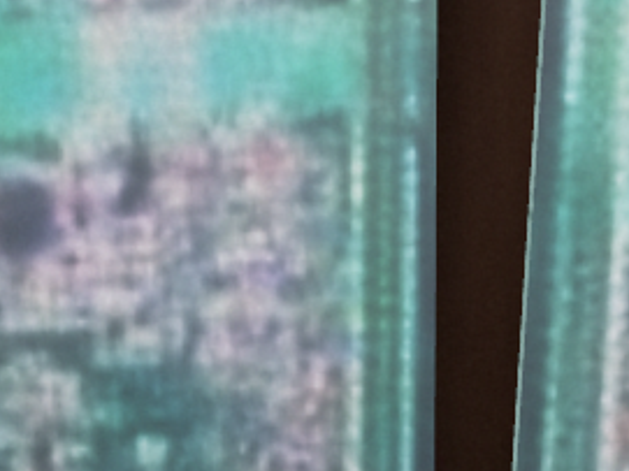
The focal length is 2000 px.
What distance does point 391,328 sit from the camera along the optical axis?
15.6 centimetres

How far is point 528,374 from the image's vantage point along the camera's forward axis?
15.7 cm

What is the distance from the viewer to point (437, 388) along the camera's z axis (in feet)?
0.589

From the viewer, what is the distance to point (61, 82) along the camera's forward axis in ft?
0.493

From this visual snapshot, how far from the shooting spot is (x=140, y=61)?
0.494 feet

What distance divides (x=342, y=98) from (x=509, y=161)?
1.12 inches

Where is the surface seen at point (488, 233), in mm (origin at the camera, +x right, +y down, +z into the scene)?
(15, 0, 178)

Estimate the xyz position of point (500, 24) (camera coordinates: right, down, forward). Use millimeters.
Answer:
(16, -18, 174)

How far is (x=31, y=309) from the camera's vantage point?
0.153 m

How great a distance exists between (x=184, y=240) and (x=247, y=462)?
1.8 cm

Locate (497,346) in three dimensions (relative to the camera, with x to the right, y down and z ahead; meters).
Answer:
(0.016, 0.010, 0.179)

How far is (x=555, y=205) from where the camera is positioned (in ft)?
0.510

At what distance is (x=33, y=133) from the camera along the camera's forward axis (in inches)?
5.94

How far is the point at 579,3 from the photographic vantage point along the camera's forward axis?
0.502ft
